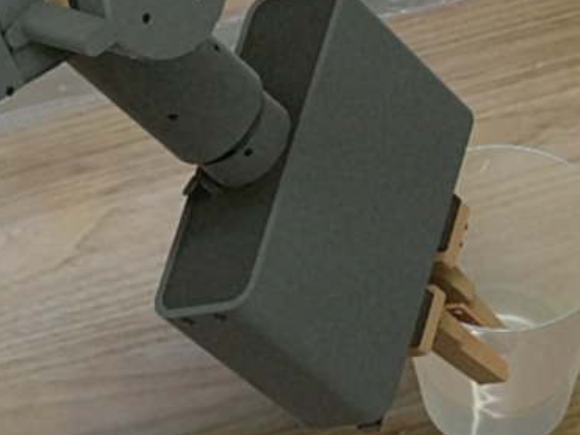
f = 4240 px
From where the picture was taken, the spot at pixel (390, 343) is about 1.56 meters away.
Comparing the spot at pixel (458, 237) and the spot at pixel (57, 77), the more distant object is the spot at pixel (57, 77).
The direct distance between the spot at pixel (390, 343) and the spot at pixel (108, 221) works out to 0.28 meters.
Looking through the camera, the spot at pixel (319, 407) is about 1.56 meters away.
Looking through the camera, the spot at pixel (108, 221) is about 1.81 meters away.
